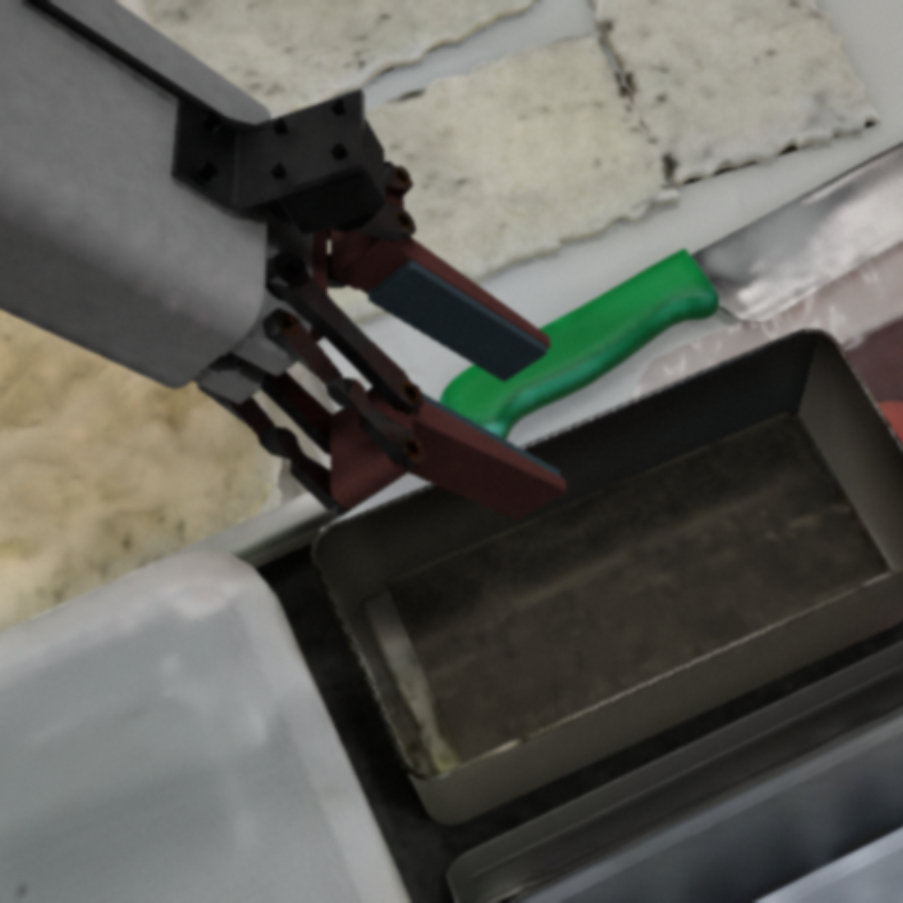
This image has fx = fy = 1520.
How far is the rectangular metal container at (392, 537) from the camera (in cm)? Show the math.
Real span ≈ 12.5 cm
Opposite edges: (577, 422), (705, 710)
Span in the image = sqrt((705 - 577)^2 + (710 - 422)^2) = 315 px
Depth = focal length * real span / span in the image = 1520 * 12.5 / 315 = 60.3 cm
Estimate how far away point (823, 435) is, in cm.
64.7
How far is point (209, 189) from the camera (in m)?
0.366
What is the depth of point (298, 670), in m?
0.502
